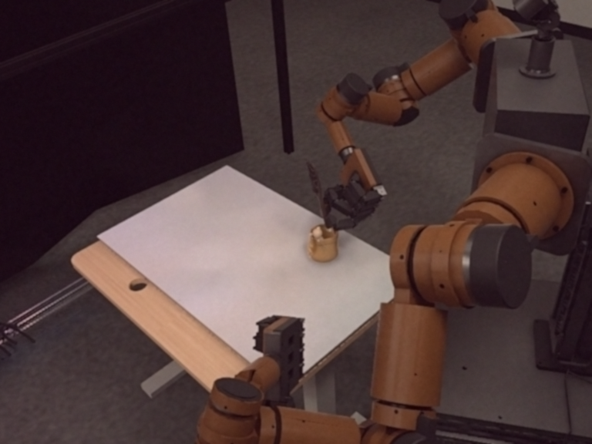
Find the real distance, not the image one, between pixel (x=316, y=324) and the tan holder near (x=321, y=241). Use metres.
0.24

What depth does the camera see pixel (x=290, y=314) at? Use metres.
1.55

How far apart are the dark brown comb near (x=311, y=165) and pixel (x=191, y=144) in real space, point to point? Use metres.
1.58

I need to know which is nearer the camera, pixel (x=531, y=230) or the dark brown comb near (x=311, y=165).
pixel (x=531, y=230)

